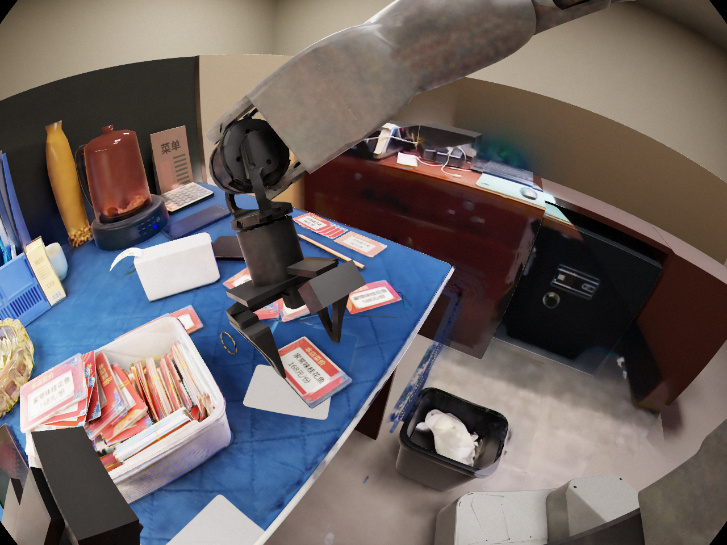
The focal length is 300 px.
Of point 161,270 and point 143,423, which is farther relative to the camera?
point 161,270

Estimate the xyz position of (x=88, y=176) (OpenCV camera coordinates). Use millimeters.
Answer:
(-580, -203, 432)

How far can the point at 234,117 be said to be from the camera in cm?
22.0

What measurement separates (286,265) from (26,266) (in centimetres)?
51.2

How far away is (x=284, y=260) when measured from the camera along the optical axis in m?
0.268

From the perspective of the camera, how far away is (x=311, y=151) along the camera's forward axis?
0.773 feet

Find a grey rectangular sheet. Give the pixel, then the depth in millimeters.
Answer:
(268, 389), 312 millimeters

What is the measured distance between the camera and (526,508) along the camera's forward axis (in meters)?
0.562

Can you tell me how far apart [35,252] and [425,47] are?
25.33 inches

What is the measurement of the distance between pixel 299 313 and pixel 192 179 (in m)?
0.684

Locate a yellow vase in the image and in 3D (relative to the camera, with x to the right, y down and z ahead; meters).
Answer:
(61, 184), at (-0.683, -0.199, 0.420)

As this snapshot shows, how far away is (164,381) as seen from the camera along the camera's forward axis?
0.273 meters

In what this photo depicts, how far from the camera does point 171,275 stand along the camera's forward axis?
0.407m

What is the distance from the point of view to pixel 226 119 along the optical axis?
0.221m

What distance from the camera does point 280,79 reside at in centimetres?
19.5

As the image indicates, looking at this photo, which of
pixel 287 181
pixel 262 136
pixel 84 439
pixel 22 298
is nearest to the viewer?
pixel 84 439

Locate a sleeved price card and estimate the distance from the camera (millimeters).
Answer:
(300, 374), 330 millimeters

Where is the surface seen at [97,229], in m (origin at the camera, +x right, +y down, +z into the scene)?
(-0.583, -0.094, 0.482)

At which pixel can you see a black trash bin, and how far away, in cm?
(491, 424), 77.3 cm

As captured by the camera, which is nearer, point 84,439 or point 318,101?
point 84,439

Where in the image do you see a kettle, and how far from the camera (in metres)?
(108,189), 0.455 metres

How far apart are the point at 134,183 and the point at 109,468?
56.8 cm
